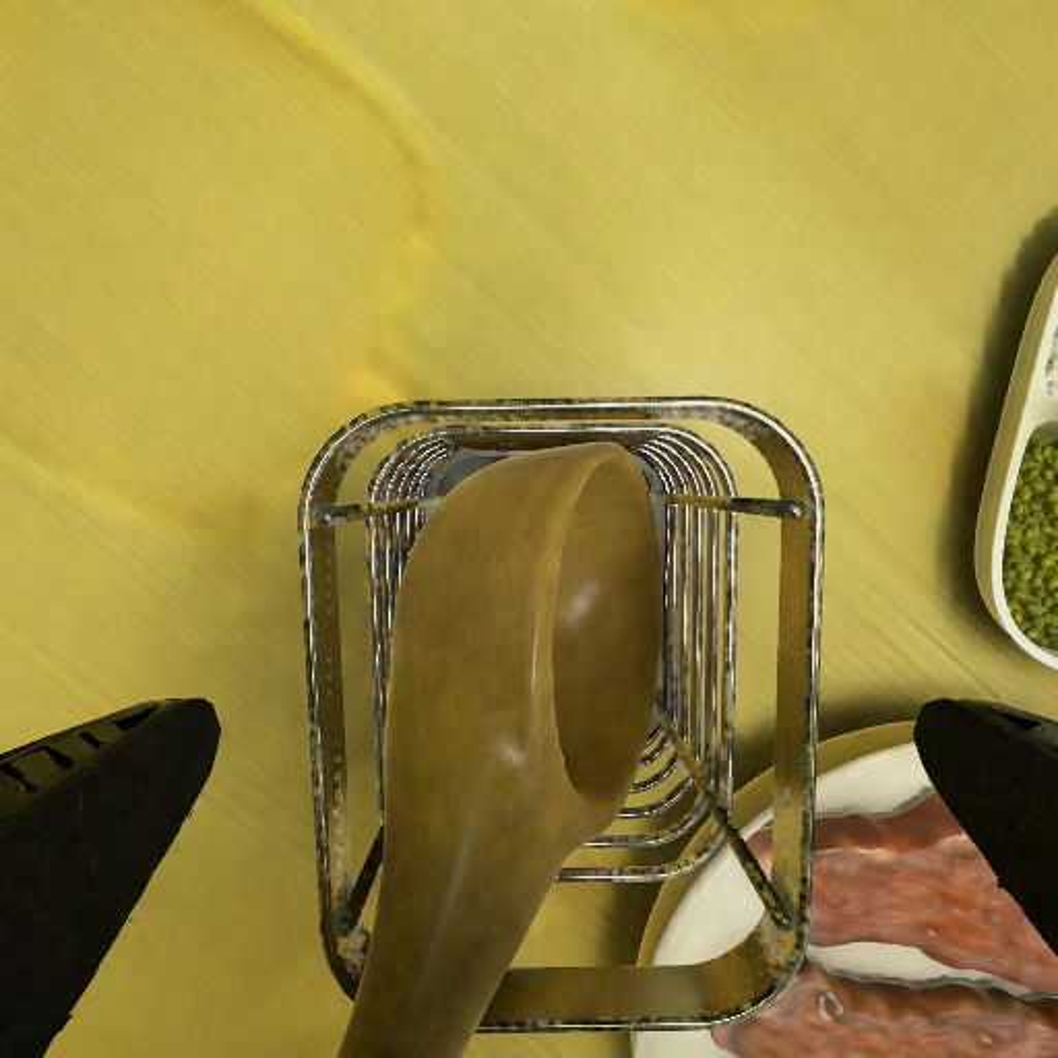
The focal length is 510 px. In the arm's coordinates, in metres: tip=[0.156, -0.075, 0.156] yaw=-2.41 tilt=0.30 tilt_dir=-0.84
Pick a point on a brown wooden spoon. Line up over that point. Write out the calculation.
Brown wooden spoon: at (573, 695)
Spot straight below the gripper: (546, 570)
Gap right in the image ≈ 0.008 m
Gap up in the image ≈ -0.035 m
Image right, in the arm's axes = (cos(yaw), sin(yaw)) = (cos(-2.41), sin(-2.41)) = (-0.744, -0.668)
Image up, in the arm's axes = (-sin(yaw), cos(yaw)) = (0.668, -0.744)
Move = gap right · image right + gap up · image up = 0.008 · (-0.744, -0.668) + (-0.035) · (0.668, -0.744) = (-0.029, 0.021) m
Target = tip + move = (0.156, -0.075) + (-0.029, 0.021) = (0.127, -0.054) m
Length of the move = √((-0.029)² + 0.021²) = 0.036 m
Lined up before moving (within 0.02 m)? 0.036 ≥ 0.02, so no
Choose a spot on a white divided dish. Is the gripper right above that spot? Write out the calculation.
White divided dish: at (1021, 399)
Spot straight below the gripper: (546, 570)
Gap right in the image ≈ 0.149 m
Gap up in the image ≈ 0.052 m
Image right, in the arm's axes = (cos(yaw), sin(yaw)) = (cos(-2.41), sin(-2.41)) = (-0.744, -0.668)
Image up, in the arm's axes = (-sin(yaw), cos(yaw)) = (0.668, -0.744)
Move = gap right · image right + gap up · image up = 0.149 · (-0.744, -0.668) + 0.052 · (0.668, -0.744) = (-0.076, -0.138) m
Target = tip + move = (0.156, -0.075) + (-0.076, -0.138) = (0.080, -0.213) m
Length of the move = √((-0.076)² + (-0.138)²) = 0.158 m
Lined up (within 0.02 m)? 0.158 ≥ 0.02, so no
